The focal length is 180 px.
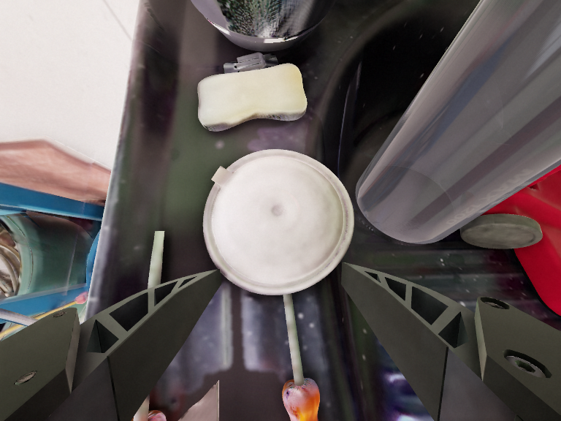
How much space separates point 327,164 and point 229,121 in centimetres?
10.0

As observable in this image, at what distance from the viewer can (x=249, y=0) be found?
4.38 inches

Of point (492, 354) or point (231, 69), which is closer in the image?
point (492, 354)

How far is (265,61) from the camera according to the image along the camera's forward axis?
15.9cm

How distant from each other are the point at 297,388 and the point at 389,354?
0.064 meters

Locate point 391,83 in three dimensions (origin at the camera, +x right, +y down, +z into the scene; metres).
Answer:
(0.147, -0.169, 0.242)

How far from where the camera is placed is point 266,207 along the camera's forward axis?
118mm

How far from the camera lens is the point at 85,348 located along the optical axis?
5.2 centimetres

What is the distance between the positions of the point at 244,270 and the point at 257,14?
0.166 meters

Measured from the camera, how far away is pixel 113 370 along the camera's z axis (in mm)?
51

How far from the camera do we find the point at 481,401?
4.2 cm

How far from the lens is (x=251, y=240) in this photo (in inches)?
4.49

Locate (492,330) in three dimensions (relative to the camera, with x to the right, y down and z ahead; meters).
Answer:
(0.053, 0.030, 0.046)

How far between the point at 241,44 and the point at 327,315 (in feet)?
0.737

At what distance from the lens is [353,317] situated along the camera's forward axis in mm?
169

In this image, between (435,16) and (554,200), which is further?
(435,16)

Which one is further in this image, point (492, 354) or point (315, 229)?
point (315, 229)
